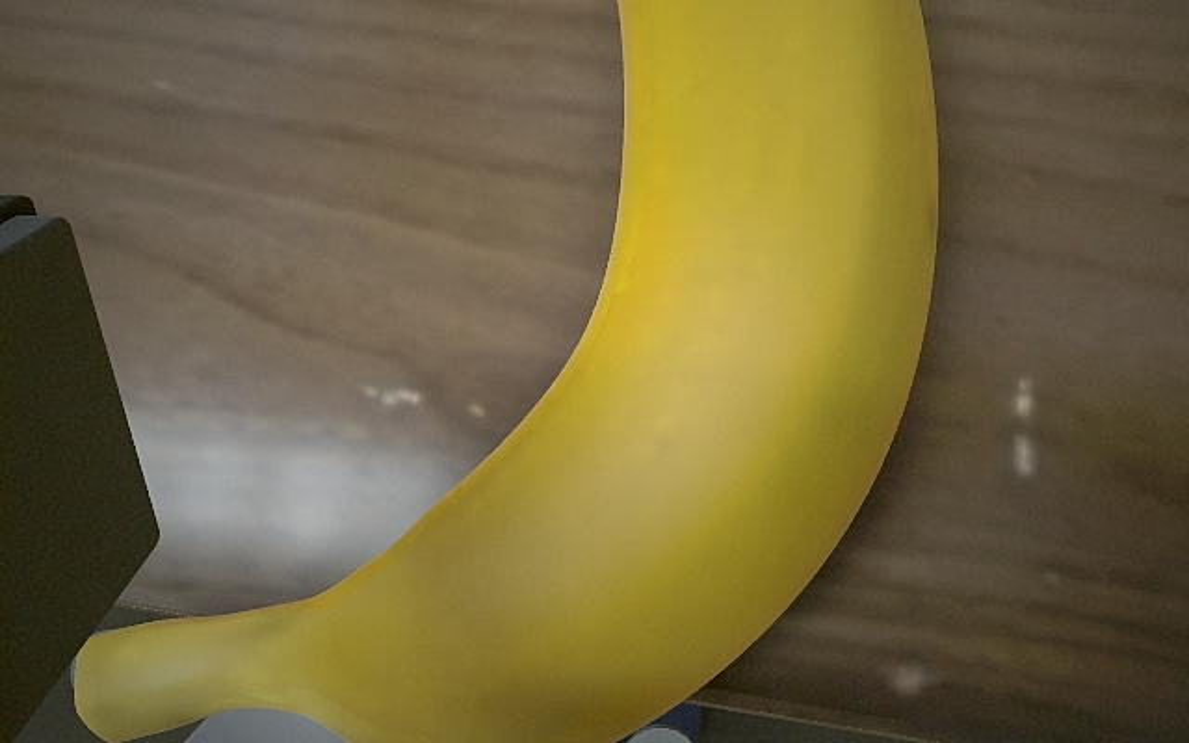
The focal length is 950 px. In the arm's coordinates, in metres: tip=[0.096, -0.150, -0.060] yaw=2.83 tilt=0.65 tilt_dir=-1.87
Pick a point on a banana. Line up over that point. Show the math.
Banana: pixel (699, 417)
Going straight down, the gripper lands at: (665, 438)
Gap right in the image ≈ 0.004 m
Gap up in the image ≈ 0.002 m
Image right, in the arm's axes = (cos(yaw), sin(yaw)) = (cos(2.83), sin(2.83)) = (-0.952, 0.307)
Image up, in the arm's axes = (-sin(yaw), cos(yaw)) = (-0.307, -0.952)
Move = gap right × image right + gap up × image up = 0.004 × (-0.952, 0.307) + 0.002 × (-0.307, -0.952) = (-0.004, -0.001) m
New position = tip + move = (0.096, -0.150) + (-0.004, -0.001) = (0.092, -0.151) m
Distance to move = √((-0.004)² + (-0.001)²) = 0.004 m
Lined up to begin with (within 0.02 m)? 0.004 < 0.02, so yes
